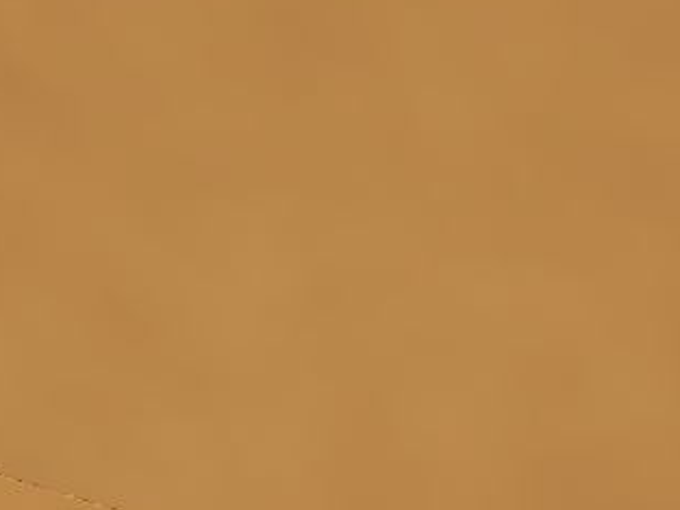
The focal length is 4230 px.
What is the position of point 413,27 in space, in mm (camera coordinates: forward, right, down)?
(748, 13, -40)

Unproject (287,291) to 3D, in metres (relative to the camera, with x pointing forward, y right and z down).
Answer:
(0.791, -0.010, 0.007)

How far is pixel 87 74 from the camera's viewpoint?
78.0 centimetres

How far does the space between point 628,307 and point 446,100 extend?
51 millimetres

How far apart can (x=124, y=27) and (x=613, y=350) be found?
107 mm

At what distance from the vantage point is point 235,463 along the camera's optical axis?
2.685 feet

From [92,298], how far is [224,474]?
0.044 meters

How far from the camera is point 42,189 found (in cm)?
79.9

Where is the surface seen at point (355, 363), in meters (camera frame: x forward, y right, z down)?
(0.794, 0.003, 0.020)

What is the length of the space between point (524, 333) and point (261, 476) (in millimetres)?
70

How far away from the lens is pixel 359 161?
0.768 m

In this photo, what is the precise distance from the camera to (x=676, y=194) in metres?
0.747

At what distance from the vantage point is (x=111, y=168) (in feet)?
2.591

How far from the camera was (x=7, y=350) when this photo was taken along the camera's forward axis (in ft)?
2.703

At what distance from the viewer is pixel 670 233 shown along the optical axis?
2.466ft

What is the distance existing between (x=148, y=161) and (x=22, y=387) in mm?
66

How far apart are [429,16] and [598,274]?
5.8 centimetres

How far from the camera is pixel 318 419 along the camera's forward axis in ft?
2.640
